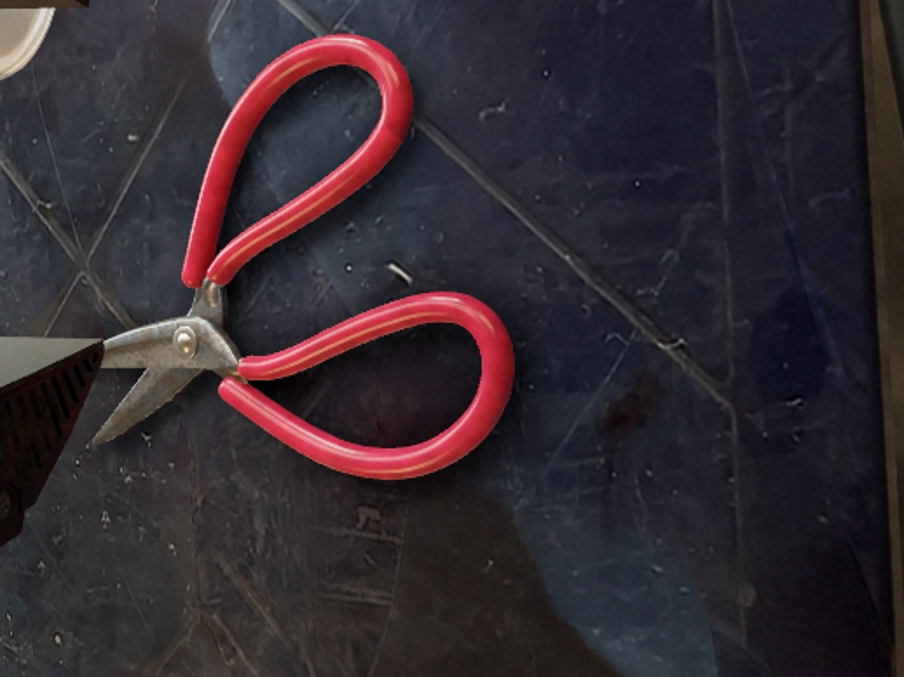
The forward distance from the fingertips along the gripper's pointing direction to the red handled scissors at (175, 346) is 8 centimetres.
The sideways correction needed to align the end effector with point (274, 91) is 4 centimetres right.
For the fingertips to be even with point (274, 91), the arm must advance 7 centimetres.
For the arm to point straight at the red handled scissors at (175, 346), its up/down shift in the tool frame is 5 centimetres down.
